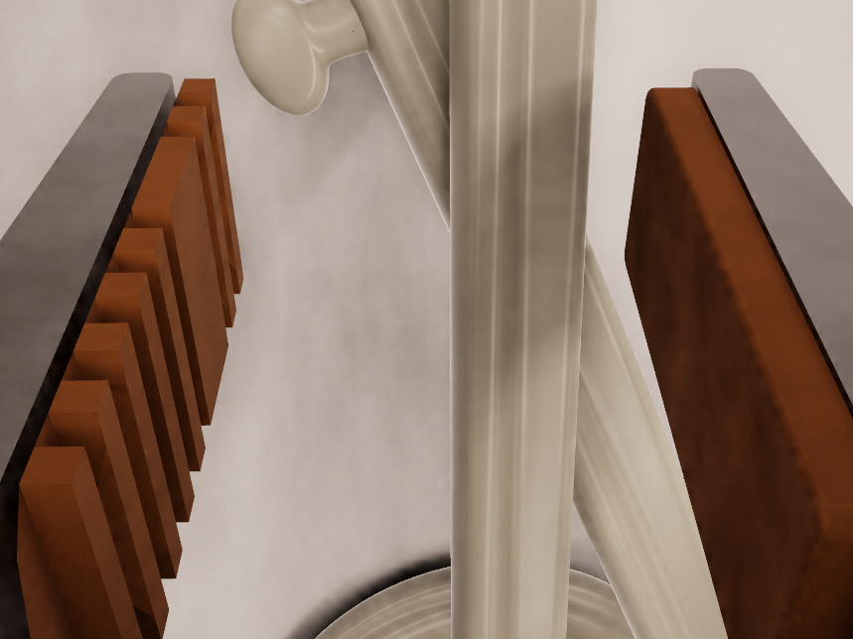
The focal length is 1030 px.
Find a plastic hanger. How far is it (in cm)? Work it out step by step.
Location: (543, 107)
Edges: (450, 345), (580, 345)
Size in the image = 580 - 450 = 130 px
Real size ≈ 1.0 cm
Depth = focal length · real size / size in the image = 1030 · 1.0 / 130 = 7.9 cm
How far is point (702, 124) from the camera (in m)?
0.064
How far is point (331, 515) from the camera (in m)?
0.129
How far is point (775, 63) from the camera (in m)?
0.118
